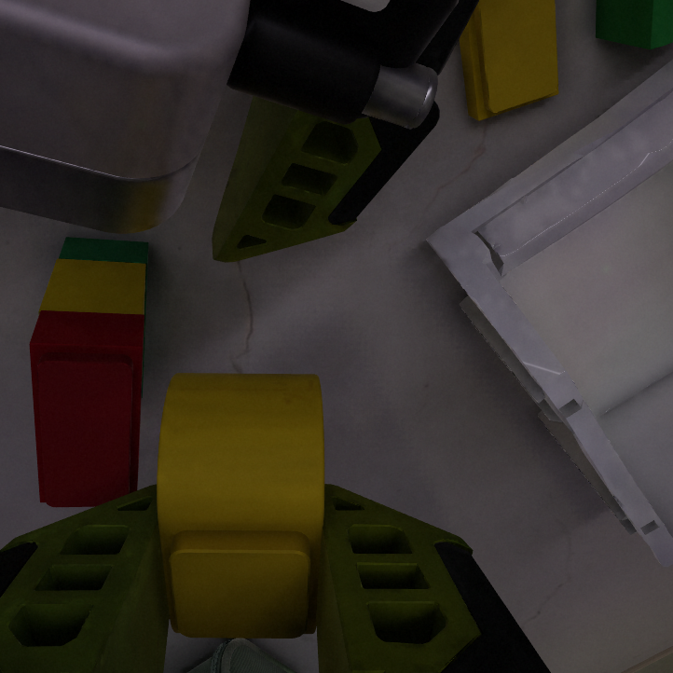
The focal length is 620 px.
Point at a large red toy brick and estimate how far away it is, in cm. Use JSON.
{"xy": [89, 385], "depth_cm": 18.4}
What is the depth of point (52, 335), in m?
0.184
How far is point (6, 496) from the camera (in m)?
0.306
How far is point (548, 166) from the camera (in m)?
0.225
